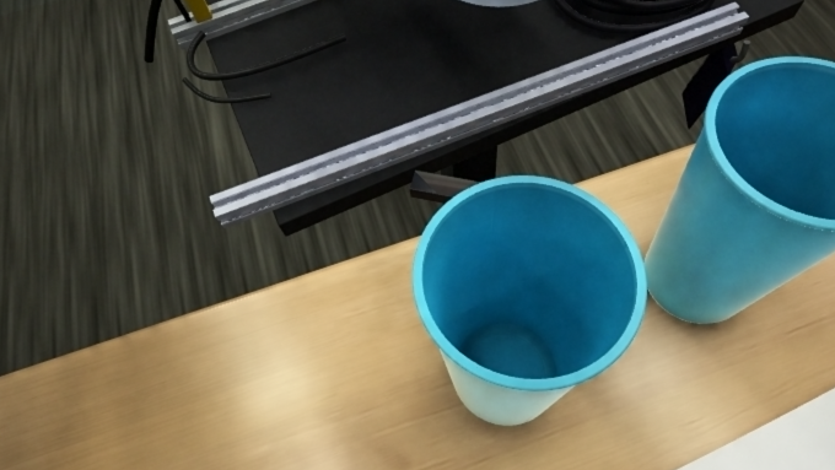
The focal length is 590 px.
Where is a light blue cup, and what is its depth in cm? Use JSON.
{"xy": [517, 290], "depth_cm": 28.5}
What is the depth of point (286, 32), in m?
0.674
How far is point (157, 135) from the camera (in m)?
1.721
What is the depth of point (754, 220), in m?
0.212
